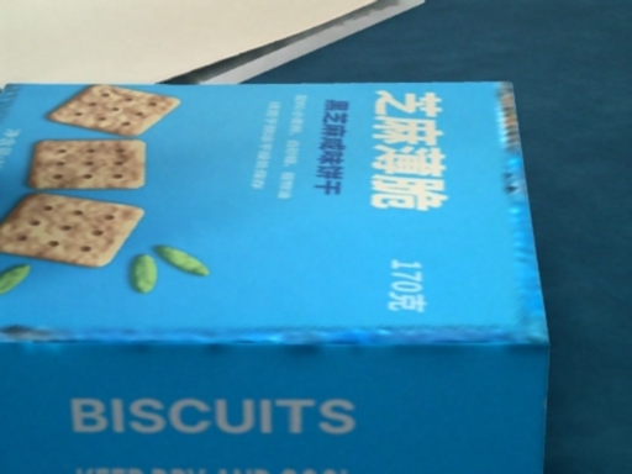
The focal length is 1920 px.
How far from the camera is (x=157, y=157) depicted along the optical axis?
473 mm

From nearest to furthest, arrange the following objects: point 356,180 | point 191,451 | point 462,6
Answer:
point 191,451 → point 356,180 → point 462,6

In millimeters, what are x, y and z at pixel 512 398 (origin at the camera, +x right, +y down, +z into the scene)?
(39, 32, 382)

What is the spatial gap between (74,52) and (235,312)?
32.1 cm

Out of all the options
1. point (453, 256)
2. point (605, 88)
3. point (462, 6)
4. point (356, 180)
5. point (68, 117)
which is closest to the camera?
point (453, 256)

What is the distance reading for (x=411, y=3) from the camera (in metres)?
0.77

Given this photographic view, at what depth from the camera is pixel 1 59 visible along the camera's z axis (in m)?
0.69

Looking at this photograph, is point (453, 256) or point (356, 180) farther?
point (356, 180)

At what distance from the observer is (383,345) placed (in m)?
0.38

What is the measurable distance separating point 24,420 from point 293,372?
0.182 feet

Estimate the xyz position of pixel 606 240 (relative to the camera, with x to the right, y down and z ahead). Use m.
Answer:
(0.083, 0.001, 0.547)

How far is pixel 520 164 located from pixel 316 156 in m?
0.05

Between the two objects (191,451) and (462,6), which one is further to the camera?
(462,6)

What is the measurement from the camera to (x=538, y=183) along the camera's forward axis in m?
0.59

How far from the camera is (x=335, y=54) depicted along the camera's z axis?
709 millimetres

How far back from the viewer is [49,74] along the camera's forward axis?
667 millimetres

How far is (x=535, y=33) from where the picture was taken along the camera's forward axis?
73.1 centimetres

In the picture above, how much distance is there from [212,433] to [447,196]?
94 millimetres

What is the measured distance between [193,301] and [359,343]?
3.9 cm

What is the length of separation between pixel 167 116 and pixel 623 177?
16.3cm

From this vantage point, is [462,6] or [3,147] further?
[462,6]

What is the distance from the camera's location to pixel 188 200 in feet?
1.47

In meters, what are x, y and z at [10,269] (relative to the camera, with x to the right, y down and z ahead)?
(-0.065, 0.007, 0.411)
